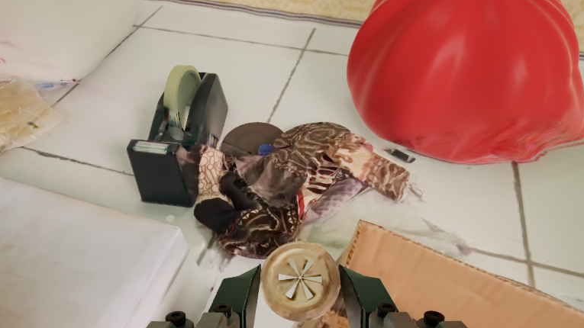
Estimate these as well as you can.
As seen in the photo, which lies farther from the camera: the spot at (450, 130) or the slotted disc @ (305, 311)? The spot at (450, 130)
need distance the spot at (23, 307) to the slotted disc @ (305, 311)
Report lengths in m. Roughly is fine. 0.17 metres
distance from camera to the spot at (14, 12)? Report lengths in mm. 424 millimetres
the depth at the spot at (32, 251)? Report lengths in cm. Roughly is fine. 23 centimetres
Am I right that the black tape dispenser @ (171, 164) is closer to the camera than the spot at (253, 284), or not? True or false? False
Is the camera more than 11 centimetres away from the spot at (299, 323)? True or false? True
